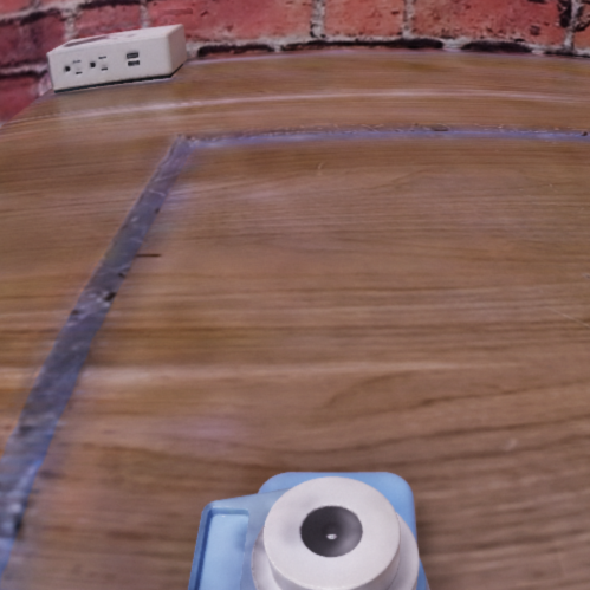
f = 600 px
Depth comparison between the point at (427,429) and the point at (267,84): which is farther?
=> The point at (267,84)
Is the point at (27,403) further back in the scene than the white box near (151,54)?
=> No
Tell me the distance between the white box near (151,54) and the point at (527,103). (Unit: centimetres) Round it.
=> Around 37 centimetres
Depth reading at the point at (352,426) (centimetres)? Round it.
=> Around 20 centimetres
How far from the camera would you say the point at (527,103) is (centimetres)? Round it.
=> Around 47 centimetres
Has the point at (477,146) got more than 70 centimetres of space between it and the camera?
=> No
Judging from the image, how far is the point at (27,403) from the point at (477,146) (centimetres)? Round it.
=> Around 32 centimetres
